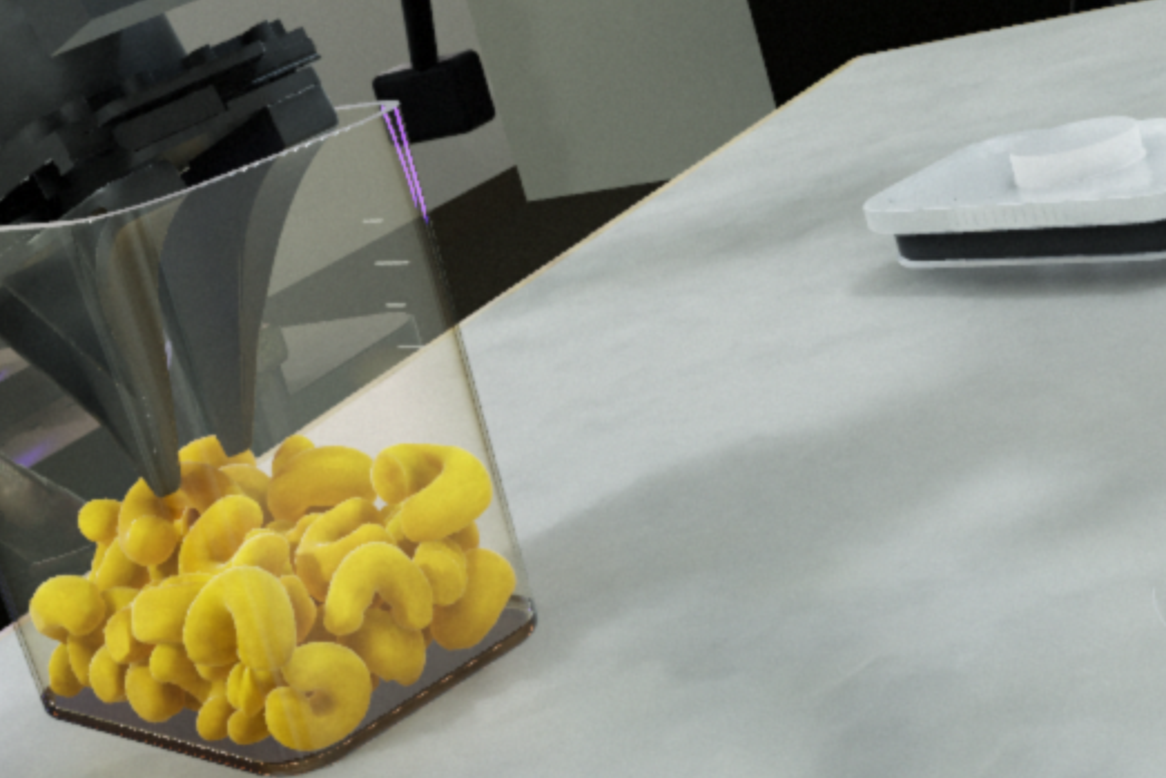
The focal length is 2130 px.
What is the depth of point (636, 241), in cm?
104.7
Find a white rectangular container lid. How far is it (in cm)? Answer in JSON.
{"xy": [1111, 177], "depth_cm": 78.7}
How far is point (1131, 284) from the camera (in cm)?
75.3
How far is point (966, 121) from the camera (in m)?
1.112
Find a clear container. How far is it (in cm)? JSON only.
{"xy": [210, 596], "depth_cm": 52.6}
